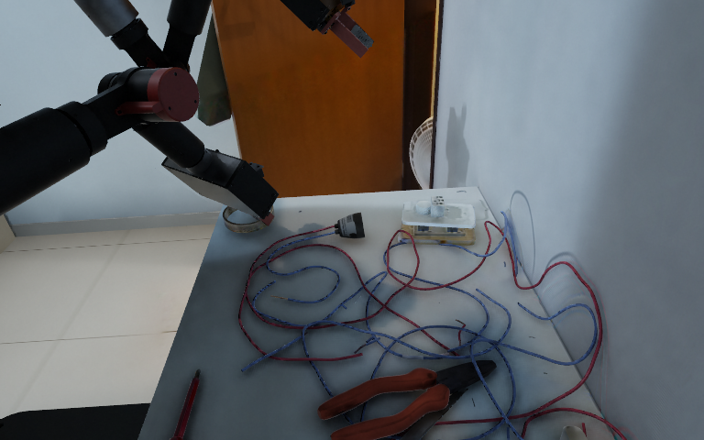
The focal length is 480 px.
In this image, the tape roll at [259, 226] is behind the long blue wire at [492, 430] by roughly 0.308 m.
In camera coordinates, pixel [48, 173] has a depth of 0.404 m.
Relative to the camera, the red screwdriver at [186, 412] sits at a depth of 0.482 m.
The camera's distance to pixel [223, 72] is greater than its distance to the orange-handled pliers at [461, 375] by 1.038 m.
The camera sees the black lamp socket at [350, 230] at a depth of 0.727 m.
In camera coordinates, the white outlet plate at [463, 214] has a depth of 0.729 m.
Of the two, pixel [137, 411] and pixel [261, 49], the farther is pixel [261, 49].
